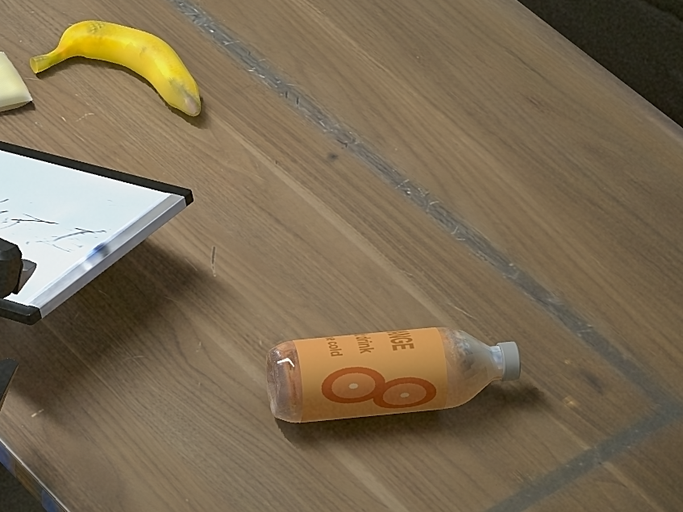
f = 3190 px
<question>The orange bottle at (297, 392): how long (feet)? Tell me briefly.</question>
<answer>close to 0.6ft</answer>
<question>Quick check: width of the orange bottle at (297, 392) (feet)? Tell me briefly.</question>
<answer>Around 0.2ft across.</answer>
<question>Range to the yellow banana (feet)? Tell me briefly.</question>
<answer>Looks like 9.8ft.</answer>
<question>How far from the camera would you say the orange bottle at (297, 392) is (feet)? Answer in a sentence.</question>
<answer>It's about 8.6ft away.</answer>
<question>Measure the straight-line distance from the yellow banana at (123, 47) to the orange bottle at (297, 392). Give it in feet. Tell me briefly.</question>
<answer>1.6ft or so.</answer>
